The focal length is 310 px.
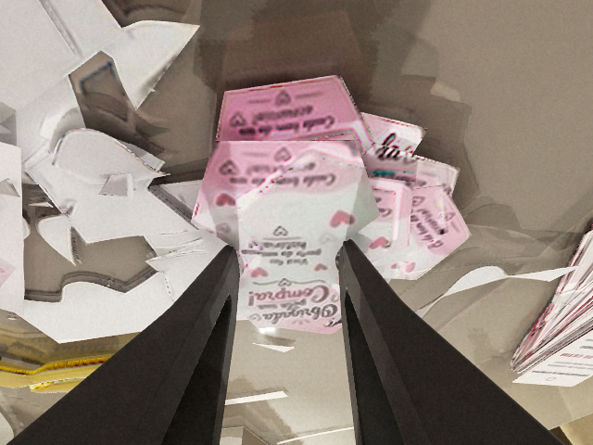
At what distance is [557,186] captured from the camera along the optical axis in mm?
106

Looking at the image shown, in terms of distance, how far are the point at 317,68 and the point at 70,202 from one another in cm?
9.1

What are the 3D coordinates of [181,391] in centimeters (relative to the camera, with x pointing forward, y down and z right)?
(5.7, 3.1, -2.1)

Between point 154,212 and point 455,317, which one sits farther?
point 455,317

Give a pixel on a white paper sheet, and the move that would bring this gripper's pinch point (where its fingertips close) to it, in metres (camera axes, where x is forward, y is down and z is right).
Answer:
(75, 25), offset (-0.031, -0.055, -0.047)

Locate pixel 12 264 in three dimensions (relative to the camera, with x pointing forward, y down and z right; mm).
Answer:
(119, 16, -107)

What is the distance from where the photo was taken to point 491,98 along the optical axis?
0.086 meters

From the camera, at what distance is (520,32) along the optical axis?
0.075 meters

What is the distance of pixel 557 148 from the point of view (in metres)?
0.096

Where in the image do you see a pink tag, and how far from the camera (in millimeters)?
(281, 281), 107 millimeters

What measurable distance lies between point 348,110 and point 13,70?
8.3 centimetres

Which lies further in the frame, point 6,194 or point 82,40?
point 6,194

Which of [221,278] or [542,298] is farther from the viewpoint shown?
[542,298]

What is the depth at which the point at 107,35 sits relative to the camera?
7.2 centimetres

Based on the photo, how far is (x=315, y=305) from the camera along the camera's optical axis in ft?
0.383

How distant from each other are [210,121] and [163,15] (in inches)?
1.04

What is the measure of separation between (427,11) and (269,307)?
0.328ft

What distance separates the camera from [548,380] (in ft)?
0.623

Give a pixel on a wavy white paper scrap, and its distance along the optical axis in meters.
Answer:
[478,273], 0.117 meters

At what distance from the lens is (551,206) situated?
0.111 meters
